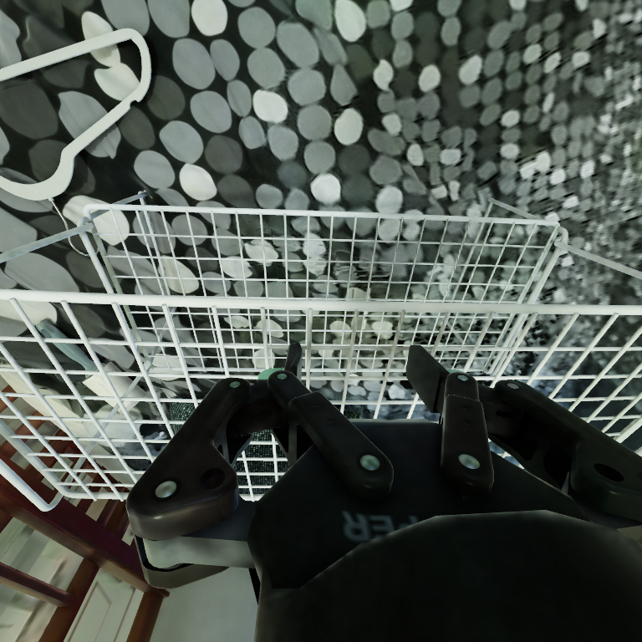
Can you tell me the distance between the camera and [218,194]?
0.44 metres

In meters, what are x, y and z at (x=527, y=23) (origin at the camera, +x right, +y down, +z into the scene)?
(0.266, -0.382, 0.360)

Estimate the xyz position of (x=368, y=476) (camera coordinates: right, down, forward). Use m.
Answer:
(0.011, 0.037, 0.066)

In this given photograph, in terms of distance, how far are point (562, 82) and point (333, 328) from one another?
1.652 ft

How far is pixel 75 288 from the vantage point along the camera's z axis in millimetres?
513

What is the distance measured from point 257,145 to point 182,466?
45.2 cm

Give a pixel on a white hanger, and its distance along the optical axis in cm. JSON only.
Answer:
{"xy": [79, 143], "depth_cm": 38.4}

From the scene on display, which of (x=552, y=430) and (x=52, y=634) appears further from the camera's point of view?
(x=52, y=634)

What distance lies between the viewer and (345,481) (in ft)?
0.23

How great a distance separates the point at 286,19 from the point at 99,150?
0.32 metres

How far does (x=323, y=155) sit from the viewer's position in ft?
1.33

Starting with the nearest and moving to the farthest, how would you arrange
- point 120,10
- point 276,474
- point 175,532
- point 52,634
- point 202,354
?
point 175,532
point 276,474
point 120,10
point 202,354
point 52,634

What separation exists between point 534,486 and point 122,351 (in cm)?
68.8

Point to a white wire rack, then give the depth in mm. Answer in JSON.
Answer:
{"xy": [104, 206], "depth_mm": 305}

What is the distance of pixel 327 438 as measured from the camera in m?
0.08

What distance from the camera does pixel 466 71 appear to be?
1.260ft

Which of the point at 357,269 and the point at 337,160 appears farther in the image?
the point at 357,269

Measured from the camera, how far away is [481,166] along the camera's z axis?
1.430 ft

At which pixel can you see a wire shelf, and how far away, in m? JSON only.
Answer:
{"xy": [624, 310], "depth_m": 0.173}

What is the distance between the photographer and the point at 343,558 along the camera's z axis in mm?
41
